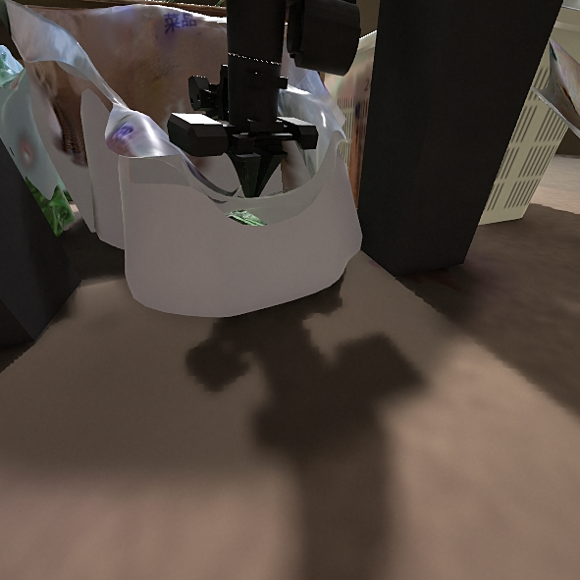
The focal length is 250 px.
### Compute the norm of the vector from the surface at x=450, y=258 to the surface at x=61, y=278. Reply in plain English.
About 59.6cm, straight-line.

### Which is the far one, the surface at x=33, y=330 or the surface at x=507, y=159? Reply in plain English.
The surface at x=507, y=159, by depth.

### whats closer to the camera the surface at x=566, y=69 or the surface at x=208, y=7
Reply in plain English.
The surface at x=566, y=69 is closer to the camera.

